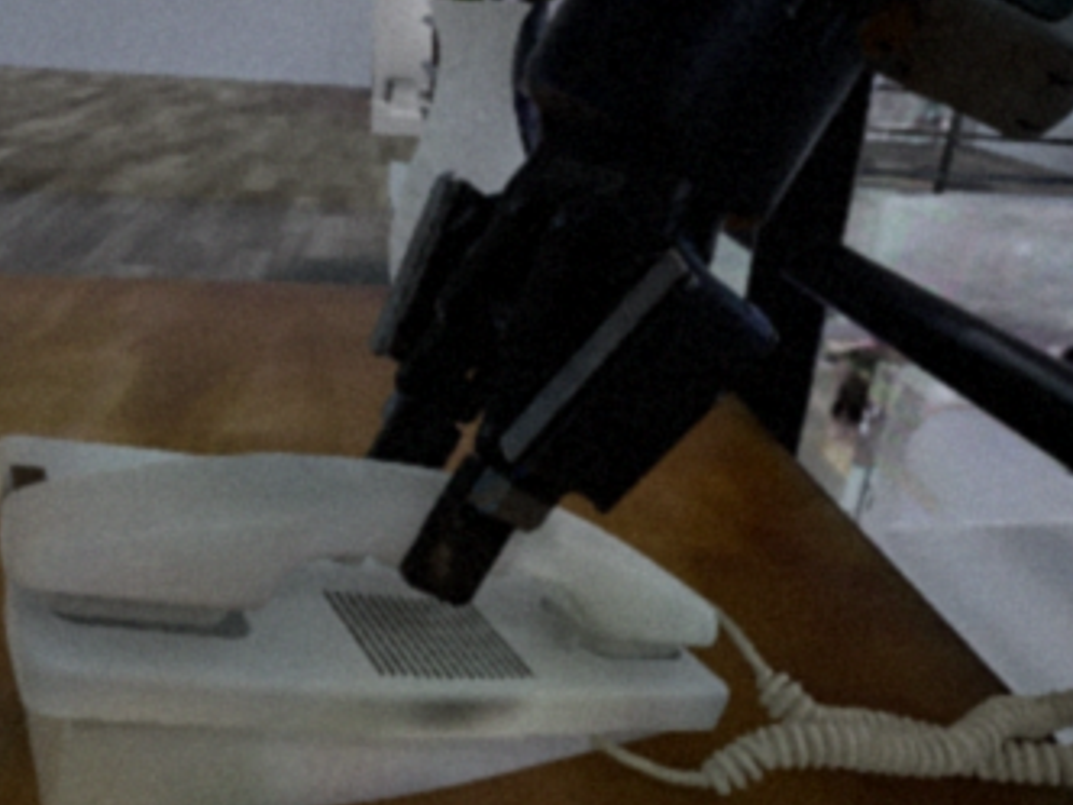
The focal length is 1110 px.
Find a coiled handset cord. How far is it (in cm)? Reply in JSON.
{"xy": [1009, 716], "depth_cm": 34.3}
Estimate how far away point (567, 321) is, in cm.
27.6
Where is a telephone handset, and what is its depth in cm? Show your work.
Pixel: (79, 551)
Edges: (0, 554), (420, 528)
Apparent span = sqrt((420 - 0)^2 + (554 - 528)^2) = 421 px
Real span: about 10.0 cm
Depth = focal length * real span / apparent span = 1110 * 10.0 / 421 = 26.4 cm
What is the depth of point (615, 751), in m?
0.34
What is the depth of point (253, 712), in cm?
27.8
